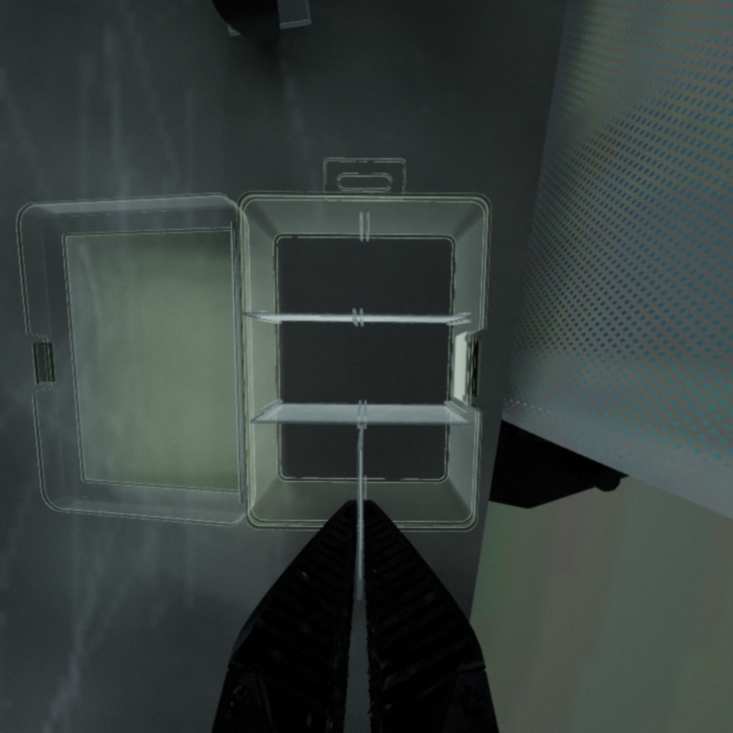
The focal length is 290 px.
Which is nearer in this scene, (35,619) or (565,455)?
(35,619)

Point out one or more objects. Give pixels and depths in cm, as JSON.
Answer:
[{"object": "clear long divider", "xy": [324, 411], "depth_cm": 16.6}, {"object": "clear short divider", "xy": [359, 552], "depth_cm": 9.9}]

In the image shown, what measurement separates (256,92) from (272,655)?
25.7cm

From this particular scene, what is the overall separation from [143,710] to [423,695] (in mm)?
285

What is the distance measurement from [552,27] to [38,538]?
455 mm

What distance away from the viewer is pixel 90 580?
0.662ft

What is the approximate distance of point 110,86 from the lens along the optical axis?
17.4 centimetres

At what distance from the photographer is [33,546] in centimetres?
20.0

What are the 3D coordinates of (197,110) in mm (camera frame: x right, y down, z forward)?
(-101, -152, 175)

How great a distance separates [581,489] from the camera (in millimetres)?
664

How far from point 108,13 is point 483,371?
306mm

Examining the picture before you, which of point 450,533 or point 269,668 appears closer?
point 269,668

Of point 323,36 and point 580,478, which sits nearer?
point 323,36

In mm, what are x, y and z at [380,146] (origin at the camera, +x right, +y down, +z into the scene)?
(8, -132, 177)

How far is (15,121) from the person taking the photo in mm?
176

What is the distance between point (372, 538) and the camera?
9.5 centimetres

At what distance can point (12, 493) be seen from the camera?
196mm

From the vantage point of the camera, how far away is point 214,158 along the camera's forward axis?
0.178 m
